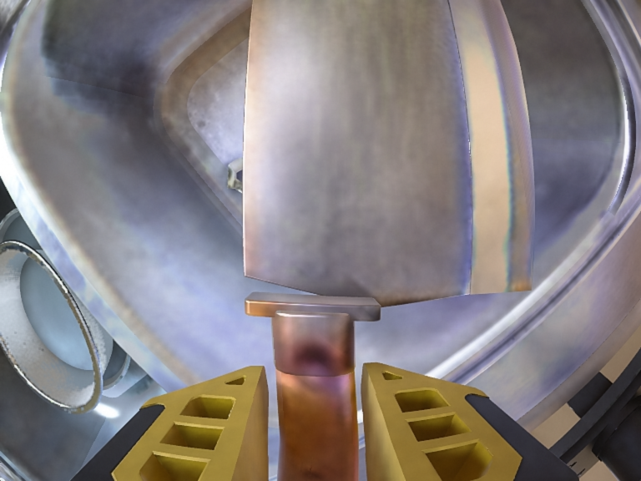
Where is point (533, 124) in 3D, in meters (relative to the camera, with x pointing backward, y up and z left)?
(-0.197, 0.090, -0.166)

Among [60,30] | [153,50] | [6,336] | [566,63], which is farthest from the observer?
[6,336]

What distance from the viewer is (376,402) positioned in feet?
0.217

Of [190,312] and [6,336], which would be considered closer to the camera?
[190,312]

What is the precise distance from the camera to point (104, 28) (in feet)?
0.478

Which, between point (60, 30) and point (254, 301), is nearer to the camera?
point (254, 301)

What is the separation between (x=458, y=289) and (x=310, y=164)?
5.6 centimetres

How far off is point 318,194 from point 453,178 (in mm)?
40

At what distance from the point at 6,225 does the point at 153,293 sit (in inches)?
11.09

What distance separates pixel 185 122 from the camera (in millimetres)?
261

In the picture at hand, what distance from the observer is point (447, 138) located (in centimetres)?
8.5

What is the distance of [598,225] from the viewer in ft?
0.425

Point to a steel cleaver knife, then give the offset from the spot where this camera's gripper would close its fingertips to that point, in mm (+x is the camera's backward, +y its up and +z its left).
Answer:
(334, 227), offset (5, 44, -5)

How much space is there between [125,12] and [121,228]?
5.88 inches

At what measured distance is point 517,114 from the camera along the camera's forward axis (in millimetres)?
88

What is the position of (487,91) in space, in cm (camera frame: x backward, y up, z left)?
(-8.6, 4.9, -5.5)

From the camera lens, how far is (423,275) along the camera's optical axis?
8.6cm

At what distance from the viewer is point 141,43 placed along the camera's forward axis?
0.186m
